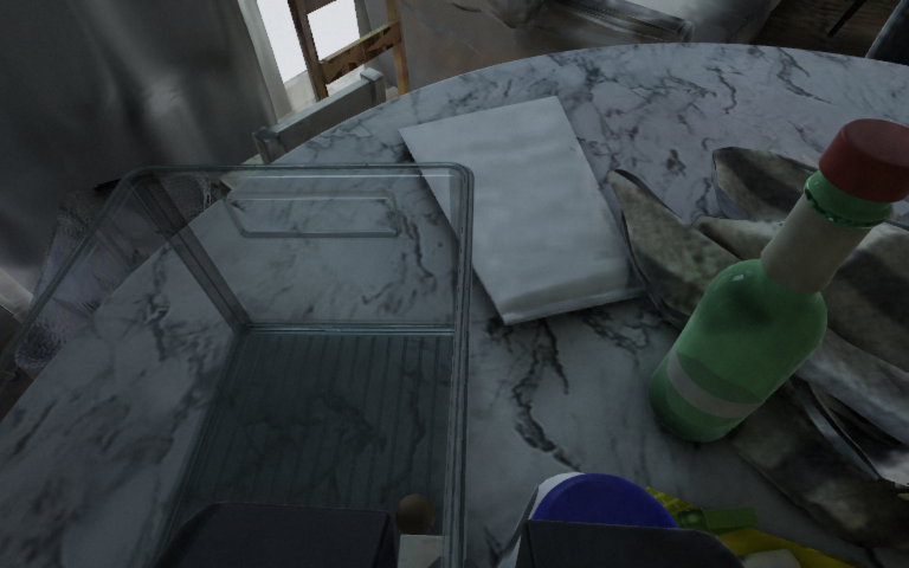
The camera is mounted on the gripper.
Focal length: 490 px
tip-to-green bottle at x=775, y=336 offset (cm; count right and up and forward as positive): [+12.5, +4.0, +7.6]
